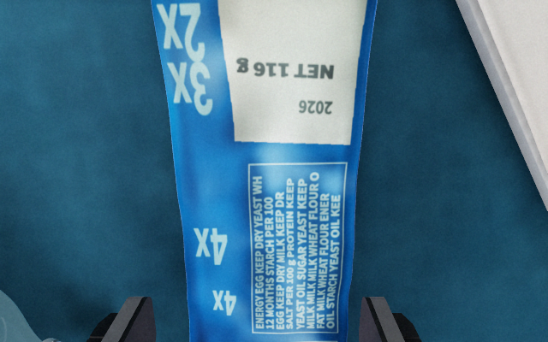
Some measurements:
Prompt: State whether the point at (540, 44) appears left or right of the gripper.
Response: That's right.

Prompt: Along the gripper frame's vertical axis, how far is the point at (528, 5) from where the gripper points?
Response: The up/down move of the end effector in its own frame that lines it up with the point at (528, 5) is 10.3 cm up.

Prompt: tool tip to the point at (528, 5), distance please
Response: The point at (528, 5) is 13.5 cm away.

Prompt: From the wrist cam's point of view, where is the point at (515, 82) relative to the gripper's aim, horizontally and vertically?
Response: 8.6 cm right and 8.0 cm up should do it.

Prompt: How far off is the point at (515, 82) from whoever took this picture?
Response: That's 11.7 cm.

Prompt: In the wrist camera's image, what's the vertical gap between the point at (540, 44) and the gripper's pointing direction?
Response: Shift 9.2 cm up to line up.

